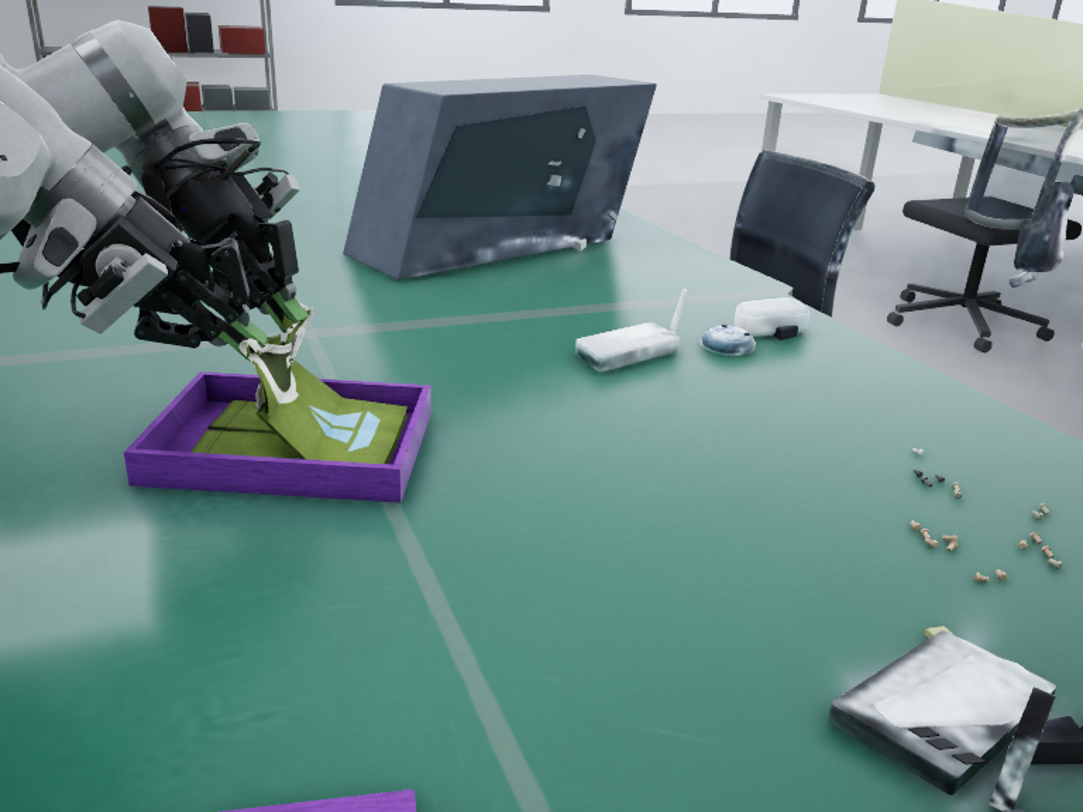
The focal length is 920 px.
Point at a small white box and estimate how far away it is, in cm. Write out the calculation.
Pixel: (770, 313)
Edge pixels: (735, 319), (809, 319)
Span in pixels = 809 - 735 = 74 px
Actual span ~ 11.7 cm
Distance = focal length * actual span / span in pixels = 920 * 11.7 / 74 = 145.5 cm
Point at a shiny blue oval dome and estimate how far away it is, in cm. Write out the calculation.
Pixel: (736, 339)
Edge pixels: (701, 339), (752, 339)
Span in pixels = 752 - 701 = 51 px
Actual span ~ 7.4 cm
Distance = focal length * actual span / span in pixels = 920 * 7.4 / 51 = 133.5 cm
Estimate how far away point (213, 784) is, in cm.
60.6
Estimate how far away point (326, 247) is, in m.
1.73
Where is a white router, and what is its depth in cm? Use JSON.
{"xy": [597, 350], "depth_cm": 126.0}
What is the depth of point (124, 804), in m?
0.59
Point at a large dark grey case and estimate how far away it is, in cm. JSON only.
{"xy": [471, 143], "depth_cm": 155.6}
